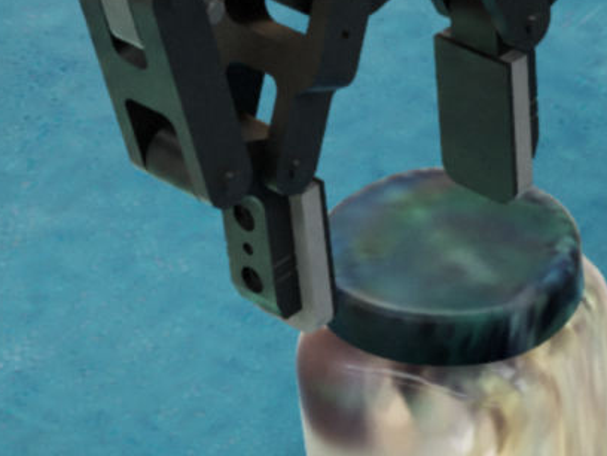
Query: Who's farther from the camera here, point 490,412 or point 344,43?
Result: Point 490,412
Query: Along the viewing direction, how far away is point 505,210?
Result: 769 millimeters
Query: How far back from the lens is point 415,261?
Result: 755 millimeters
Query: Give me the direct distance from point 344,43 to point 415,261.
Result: 143 millimeters
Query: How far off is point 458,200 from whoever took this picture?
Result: 774 millimeters
